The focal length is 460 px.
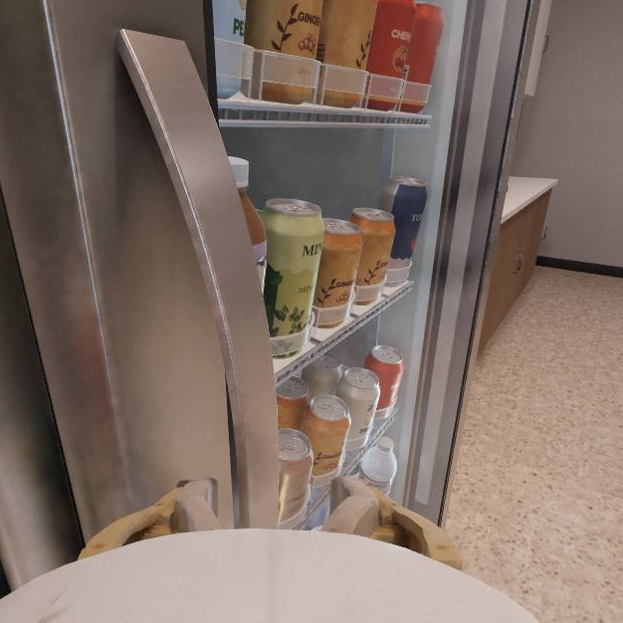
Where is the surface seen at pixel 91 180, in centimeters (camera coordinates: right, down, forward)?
(-6.7, -4.0, 13.6)

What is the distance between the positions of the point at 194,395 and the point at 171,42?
0.134 meters

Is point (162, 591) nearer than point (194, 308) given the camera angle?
Yes

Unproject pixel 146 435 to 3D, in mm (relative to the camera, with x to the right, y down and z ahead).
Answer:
(-66, 49, 178)

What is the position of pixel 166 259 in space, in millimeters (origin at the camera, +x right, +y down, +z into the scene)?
(-54, -19, 168)

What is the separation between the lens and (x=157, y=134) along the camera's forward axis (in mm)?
135

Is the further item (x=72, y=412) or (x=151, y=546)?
(x=72, y=412)

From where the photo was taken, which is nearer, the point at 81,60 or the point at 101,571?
the point at 101,571

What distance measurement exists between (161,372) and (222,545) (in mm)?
127

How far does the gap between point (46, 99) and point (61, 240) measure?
4.3 centimetres

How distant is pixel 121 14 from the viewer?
0.134m

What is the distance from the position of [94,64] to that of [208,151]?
3.9 cm

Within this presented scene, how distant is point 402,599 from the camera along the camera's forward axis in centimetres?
5.1

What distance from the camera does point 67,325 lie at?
6.45 inches

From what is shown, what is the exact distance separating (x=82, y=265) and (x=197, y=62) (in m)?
0.082

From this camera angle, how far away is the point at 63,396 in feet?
0.610

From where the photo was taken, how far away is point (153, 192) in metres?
0.157

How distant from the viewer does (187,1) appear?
0.152m

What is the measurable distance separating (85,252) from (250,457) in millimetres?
89

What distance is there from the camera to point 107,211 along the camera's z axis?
0.470 ft

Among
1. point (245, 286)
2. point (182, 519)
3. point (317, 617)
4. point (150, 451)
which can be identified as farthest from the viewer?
point (150, 451)

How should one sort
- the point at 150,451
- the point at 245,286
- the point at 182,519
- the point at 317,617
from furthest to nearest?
1. the point at 150,451
2. the point at 245,286
3. the point at 182,519
4. the point at 317,617

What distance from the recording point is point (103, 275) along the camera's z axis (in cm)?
14.7
